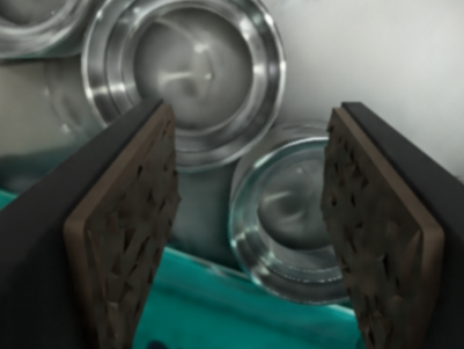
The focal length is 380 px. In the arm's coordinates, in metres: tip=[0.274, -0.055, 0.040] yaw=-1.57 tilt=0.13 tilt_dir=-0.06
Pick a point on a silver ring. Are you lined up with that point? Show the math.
Silver ring: pixel (116, 44)
Spot straight below the gripper: (249, 112)
Error right in the picture ~ -0.050 m
Error up in the picture ~ 0.025 m
Picture right, in the arm's axes = (cos(yaw), sin(yaw)) = (cos(-1.57), sin(-1.57)) = (0.001, -1.000)
Picture up, in the arm's axes = (-sin(yaw), cos(yaw)) = (1.000, 0.001)
Move = error right * picture right + error up * picture up = -0.050 * (0.001, -1.000) + 0.025 * (1.000, 0.001) = (0.025, 0.050) m
New position = tip + move = (0.274, -0.055) + (0.025, 0.050) = (0.299, -0.005) m
Distance to move = sqrt(0.025**2 + 0.050**2) = 0.056 m
Lined up (within 0.02 m)? 0.056 >= 0.02, so no
